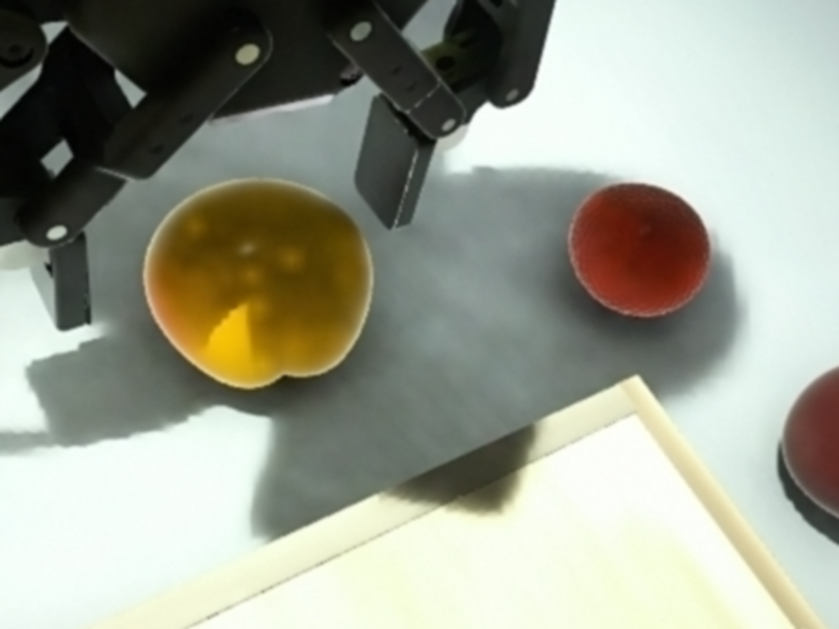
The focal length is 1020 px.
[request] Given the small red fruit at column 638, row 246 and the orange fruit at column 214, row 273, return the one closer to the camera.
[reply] orange fruit
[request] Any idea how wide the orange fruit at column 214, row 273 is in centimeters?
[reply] 5.8
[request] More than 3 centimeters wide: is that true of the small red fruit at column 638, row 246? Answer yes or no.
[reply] yes
